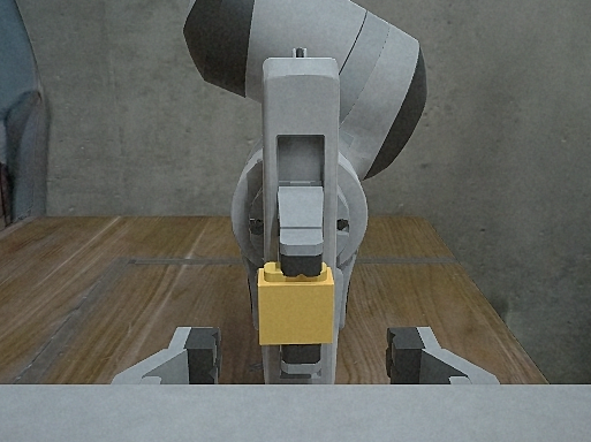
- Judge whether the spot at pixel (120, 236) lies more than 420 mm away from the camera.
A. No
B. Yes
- B. Yes
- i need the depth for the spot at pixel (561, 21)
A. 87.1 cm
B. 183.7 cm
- A. 87.1 cm
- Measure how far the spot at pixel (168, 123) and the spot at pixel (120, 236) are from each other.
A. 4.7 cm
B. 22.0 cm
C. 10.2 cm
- B. 22.0 cm
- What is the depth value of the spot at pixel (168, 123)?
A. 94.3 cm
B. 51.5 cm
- A. 94.3 cm
